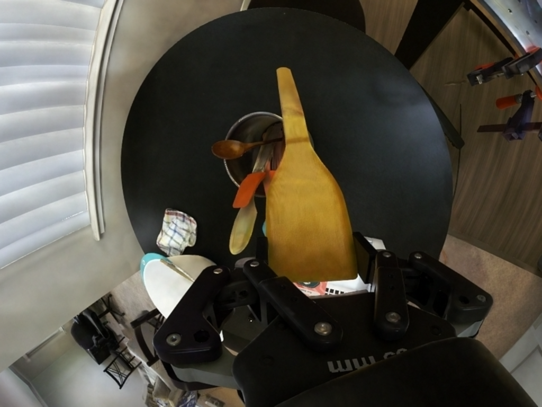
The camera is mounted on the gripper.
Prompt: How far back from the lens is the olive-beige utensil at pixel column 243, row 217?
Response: Approximately 362 mm.

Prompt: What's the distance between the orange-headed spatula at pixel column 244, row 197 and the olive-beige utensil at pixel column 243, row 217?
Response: Approximately 31 mm.

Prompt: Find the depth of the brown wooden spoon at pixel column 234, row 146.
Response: The depth is 404 mm.

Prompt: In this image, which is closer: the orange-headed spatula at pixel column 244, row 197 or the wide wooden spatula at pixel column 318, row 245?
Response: The wide wooden spatula, I think.

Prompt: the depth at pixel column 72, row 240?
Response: The depth is 655 mm.

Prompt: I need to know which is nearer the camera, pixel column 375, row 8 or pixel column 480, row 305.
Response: It's pixel column 480, row 305.

